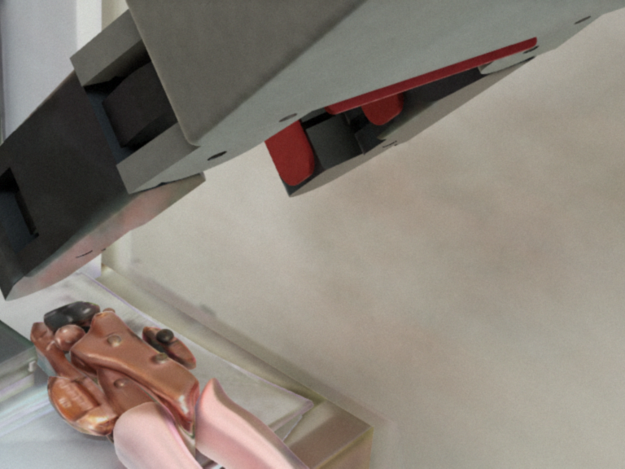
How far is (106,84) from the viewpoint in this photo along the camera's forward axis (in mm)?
402

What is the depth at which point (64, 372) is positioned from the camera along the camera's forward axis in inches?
27.31

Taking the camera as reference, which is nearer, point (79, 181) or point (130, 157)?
point (130, 157)

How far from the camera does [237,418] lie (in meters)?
0.662

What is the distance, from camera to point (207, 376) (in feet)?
2.417

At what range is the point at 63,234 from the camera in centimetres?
43.6

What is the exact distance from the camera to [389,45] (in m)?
0.332

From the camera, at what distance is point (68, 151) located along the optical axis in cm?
41.7

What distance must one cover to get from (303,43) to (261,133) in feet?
0.312

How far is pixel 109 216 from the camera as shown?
0.416 metres

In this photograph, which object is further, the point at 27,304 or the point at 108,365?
the point at 27,304

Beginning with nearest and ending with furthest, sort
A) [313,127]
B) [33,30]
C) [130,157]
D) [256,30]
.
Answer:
[256,30] → [130,157] → [313,127] → [33,30]

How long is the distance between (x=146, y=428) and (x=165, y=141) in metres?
0.299

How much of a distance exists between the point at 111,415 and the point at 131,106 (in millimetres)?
310

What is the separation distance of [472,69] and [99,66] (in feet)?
0.460

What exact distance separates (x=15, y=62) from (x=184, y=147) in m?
0.421

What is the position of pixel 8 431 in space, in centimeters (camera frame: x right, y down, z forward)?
(-14.3, 9.3, 67.8)

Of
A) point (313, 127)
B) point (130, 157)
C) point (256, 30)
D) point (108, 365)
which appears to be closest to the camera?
point (256, 30)

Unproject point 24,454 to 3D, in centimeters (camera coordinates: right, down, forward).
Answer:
(-13.3, 10.2, 66.4)

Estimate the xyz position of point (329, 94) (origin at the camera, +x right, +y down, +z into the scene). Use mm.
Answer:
(4, -35, 362)

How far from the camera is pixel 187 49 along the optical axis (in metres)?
0.332

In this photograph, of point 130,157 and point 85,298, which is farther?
point 85,298
